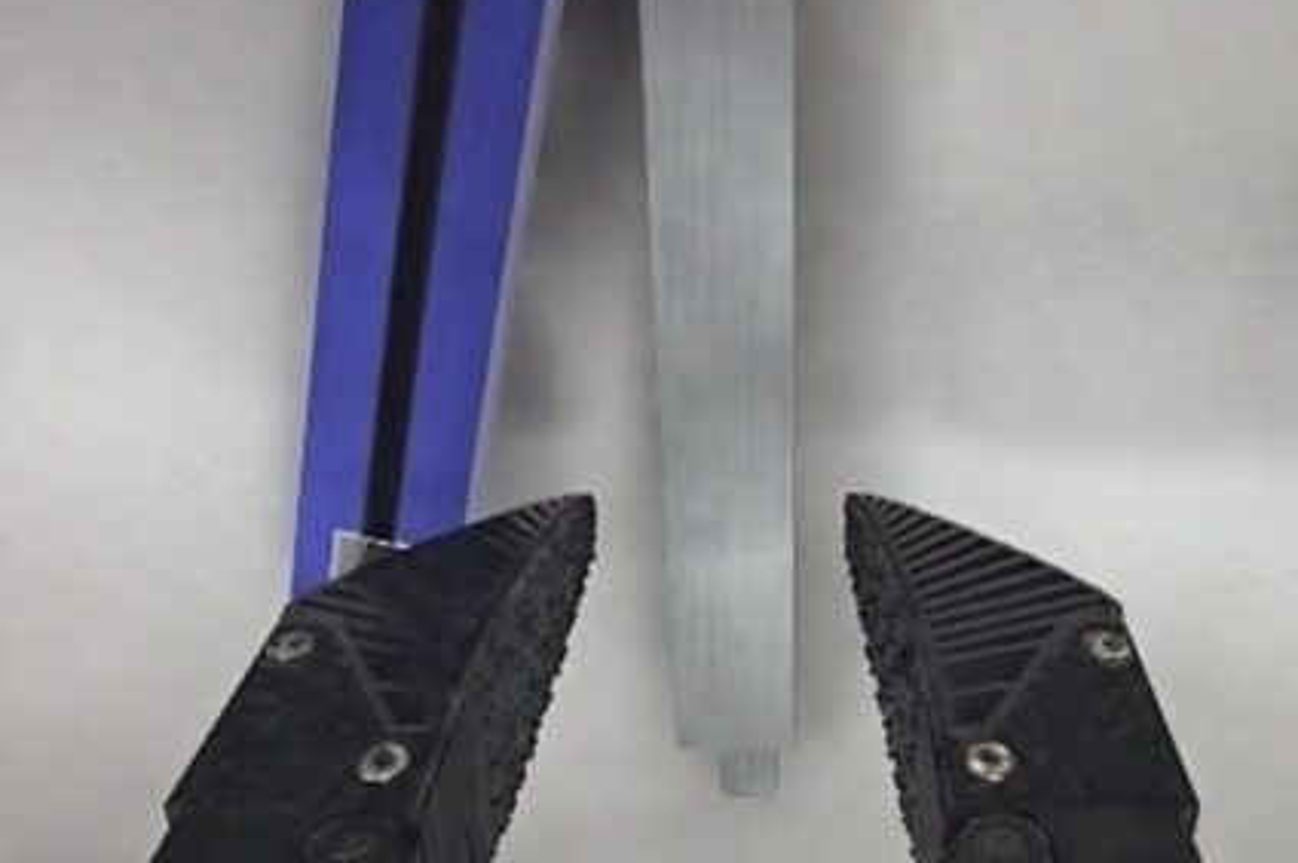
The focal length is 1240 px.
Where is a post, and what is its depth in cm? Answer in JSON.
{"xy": [705, 10], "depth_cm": 15.9}
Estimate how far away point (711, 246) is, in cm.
17.2
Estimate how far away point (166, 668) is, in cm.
22.8
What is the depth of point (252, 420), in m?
0.21
